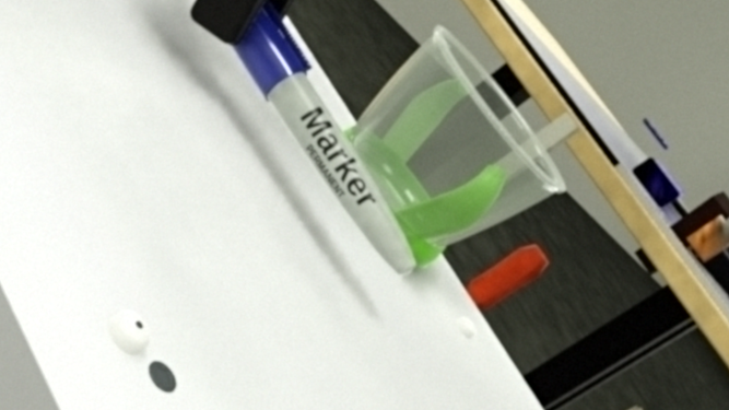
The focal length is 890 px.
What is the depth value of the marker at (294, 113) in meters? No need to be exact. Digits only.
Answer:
0.31
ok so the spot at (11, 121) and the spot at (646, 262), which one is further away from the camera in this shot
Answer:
spot at (646, 262)
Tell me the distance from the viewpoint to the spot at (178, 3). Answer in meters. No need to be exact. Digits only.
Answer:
0.36
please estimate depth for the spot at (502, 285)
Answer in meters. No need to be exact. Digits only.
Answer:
0.72
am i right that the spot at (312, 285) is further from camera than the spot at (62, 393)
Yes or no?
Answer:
yes
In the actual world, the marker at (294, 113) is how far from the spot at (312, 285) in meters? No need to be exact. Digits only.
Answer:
0.06
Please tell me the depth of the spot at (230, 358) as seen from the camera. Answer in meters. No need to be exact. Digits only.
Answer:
0.23
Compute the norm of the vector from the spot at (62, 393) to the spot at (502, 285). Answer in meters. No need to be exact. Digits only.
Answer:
0.57
